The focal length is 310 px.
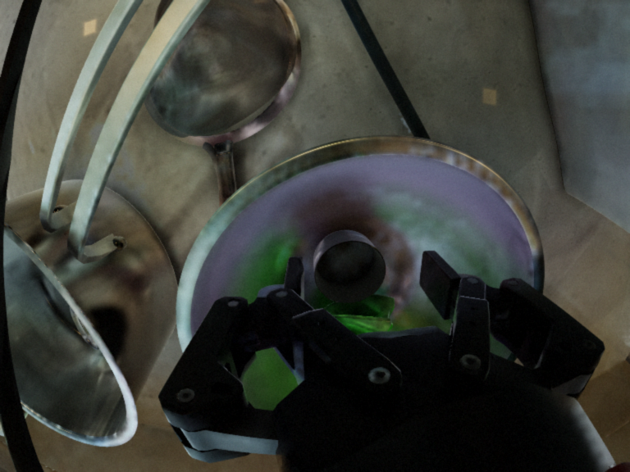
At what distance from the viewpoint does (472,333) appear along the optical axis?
8.1 cm

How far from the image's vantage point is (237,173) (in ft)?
0.61

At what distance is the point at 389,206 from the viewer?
0.620ft

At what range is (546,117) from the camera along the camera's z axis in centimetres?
17.5

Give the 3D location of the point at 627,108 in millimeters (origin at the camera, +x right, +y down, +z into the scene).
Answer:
(167, -68, 92)

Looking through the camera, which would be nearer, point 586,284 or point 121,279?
point 121,279

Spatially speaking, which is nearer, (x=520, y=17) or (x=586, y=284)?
(x=520, y=17)

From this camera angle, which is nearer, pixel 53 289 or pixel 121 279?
pixel 121 279

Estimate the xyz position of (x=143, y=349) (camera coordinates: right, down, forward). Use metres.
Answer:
(-0.096, 0.064, 0.146)

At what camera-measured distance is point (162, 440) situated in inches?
10.44

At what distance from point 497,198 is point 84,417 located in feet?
0.97

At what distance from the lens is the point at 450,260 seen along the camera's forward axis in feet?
0.64

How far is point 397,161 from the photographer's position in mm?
137

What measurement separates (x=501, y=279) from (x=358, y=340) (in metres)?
0.13

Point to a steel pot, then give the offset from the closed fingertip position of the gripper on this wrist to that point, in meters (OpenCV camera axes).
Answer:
[87, 393], offset (-0.208, 0.110, 0.005)

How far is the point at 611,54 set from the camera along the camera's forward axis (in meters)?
0.09

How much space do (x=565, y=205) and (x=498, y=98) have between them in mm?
115

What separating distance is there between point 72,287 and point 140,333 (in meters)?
0.05
